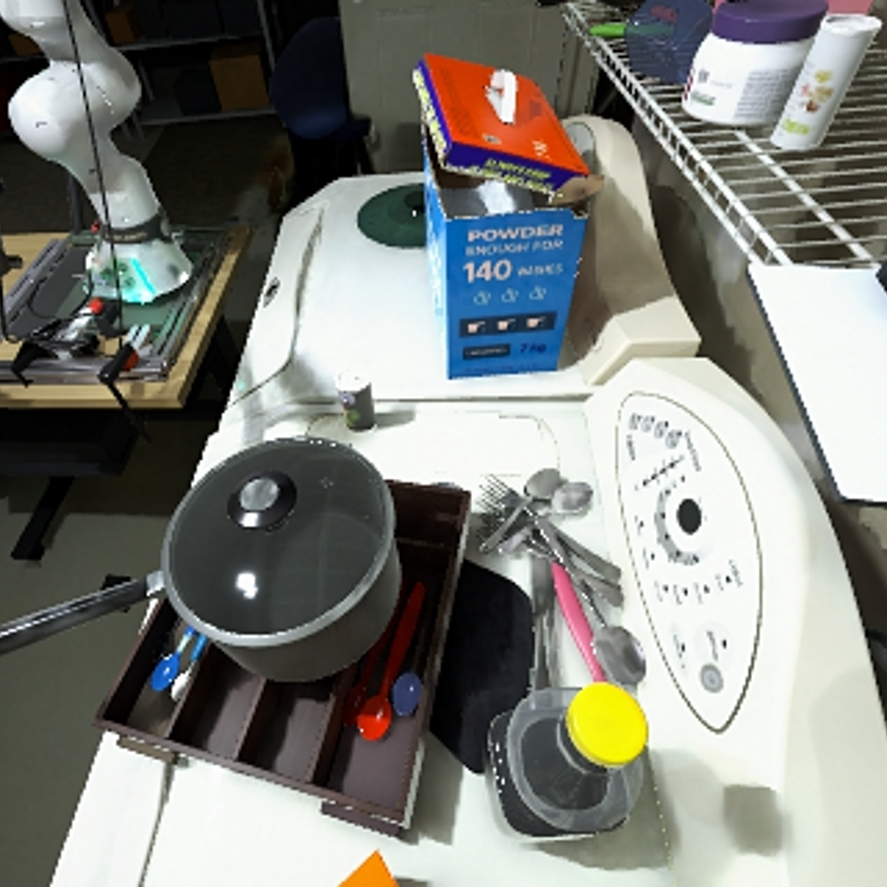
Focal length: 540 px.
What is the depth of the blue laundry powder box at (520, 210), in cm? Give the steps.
True size ~ 19.8 cm
Edge pixels: (427, 217), (589, 205)
Size in the image = sqrt((589 - 427)**2 + (217 - 205)**2) = 162 px
Distance from the camera = focal length * true size / size in the image = 540 * 19.8 / 162 = 66.0 cm
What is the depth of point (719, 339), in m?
1.06
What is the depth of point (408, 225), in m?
1.03
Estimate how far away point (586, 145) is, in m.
0.91
